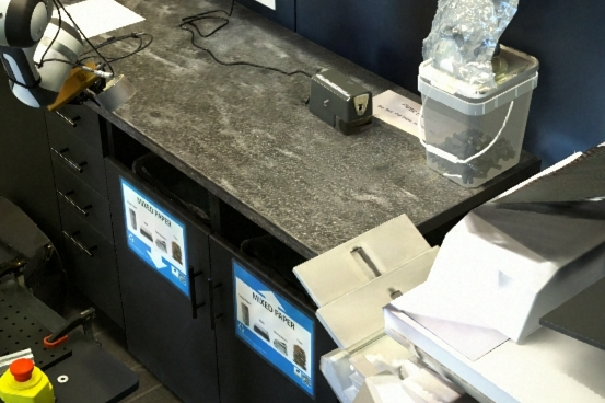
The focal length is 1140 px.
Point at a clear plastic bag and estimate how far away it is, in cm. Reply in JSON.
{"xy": [462, 55], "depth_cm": 241.6}
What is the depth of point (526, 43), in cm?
253.3
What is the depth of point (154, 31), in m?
3.179
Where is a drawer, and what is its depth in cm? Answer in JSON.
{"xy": [100, 268], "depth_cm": 324.6}
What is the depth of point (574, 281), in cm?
181.5
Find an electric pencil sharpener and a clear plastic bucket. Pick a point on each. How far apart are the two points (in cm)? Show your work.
Electric pencil sharpener: pixel (338, 107), depth ≈ 269.0 cm
Clear plastic bucket: pixel (466, 134), depth ≈ 243.3 cm
Offset across the image ≈ 28.5 cm
Depth offset = 269.0 - 243.3 = 25.7 cm
Total distance = √(offset across the image² + depth offset²) = √(28.5² + 25.7²) = 38.4 cm
